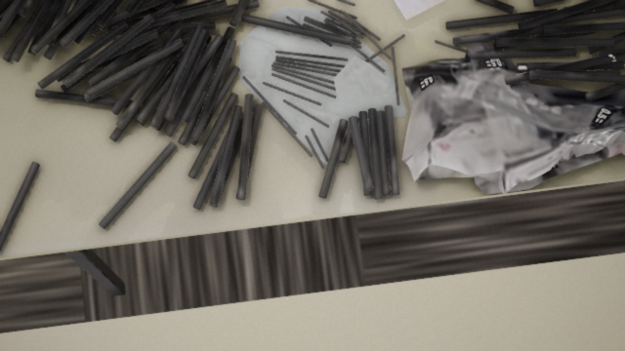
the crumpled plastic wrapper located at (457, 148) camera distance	1.73 m.
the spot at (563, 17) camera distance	1.80 m.
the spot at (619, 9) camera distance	1.81 m.
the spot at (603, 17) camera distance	1.81 m.
